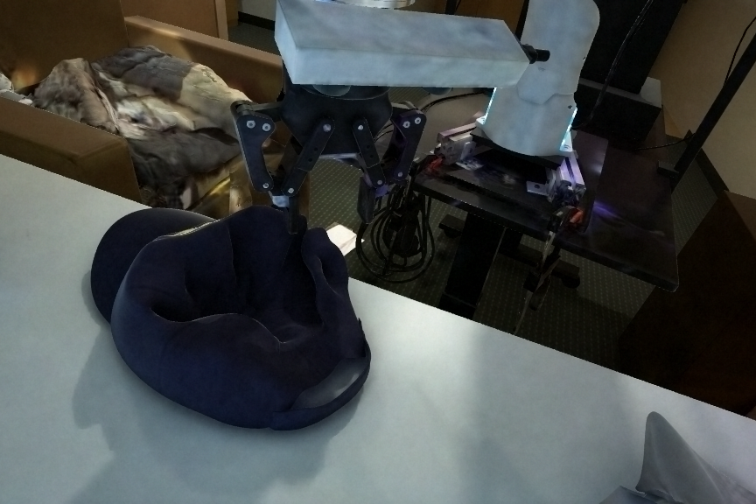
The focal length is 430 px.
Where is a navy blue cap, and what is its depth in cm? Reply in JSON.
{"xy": [240, 358], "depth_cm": 29.8}
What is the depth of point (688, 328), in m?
1.138
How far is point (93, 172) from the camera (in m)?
0.726
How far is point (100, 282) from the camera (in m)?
0.369
